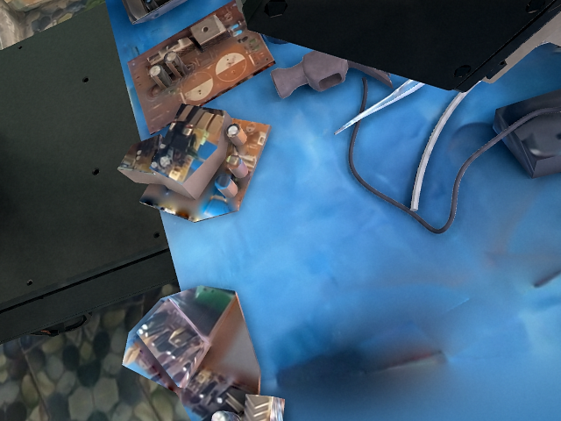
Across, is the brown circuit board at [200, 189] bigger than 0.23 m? Nope
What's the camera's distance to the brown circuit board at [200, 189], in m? Around 0.495 m
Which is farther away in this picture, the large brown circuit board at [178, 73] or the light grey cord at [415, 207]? The large brown circuit board
